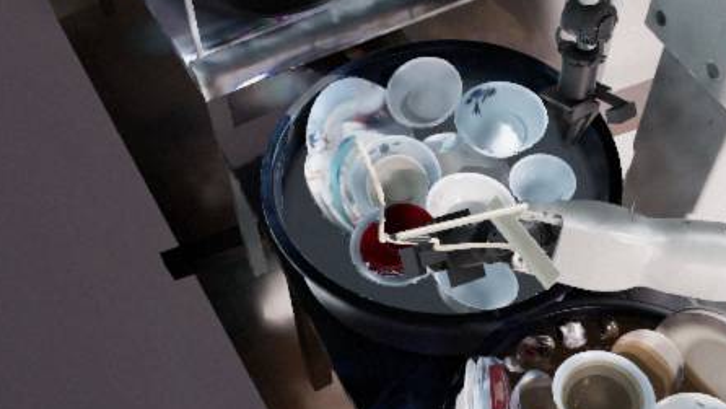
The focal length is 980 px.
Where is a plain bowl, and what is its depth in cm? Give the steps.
Pixel: (432, 96)
Opposite edges: (385, 92), (462, 92)
Apparent span = 462 - 385 = 77 px
Physical span ≈ 13.5 cm
Distance from the camera = focal length · physical span / apparent span = 980 · 13.5 / 77 = 171.8 cm
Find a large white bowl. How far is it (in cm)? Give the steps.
Pixel: (489, 132)
Opposite edges: (454, 119), (546, 119)
Apparent span = 546 - 454 = 92 px
Physical span ≈ 15.8 cm
Distance from the camera = focal length · physical span / apparent span = 980 · 15.8 / 92 = 168.3 cm
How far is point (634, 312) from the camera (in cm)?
151.8
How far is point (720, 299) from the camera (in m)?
1.302
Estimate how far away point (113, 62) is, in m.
2.935
